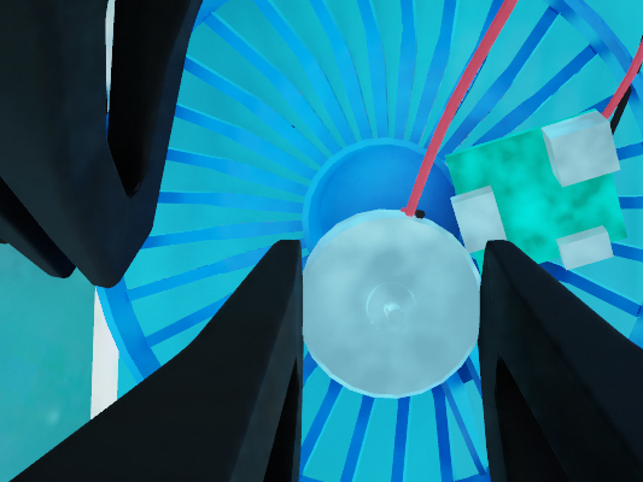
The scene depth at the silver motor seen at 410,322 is 4.5 in.
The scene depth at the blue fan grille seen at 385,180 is 6.4 in.
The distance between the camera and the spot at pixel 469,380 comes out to 6.4 in.
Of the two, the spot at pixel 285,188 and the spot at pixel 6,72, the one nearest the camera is the spot at pixel 6,72.
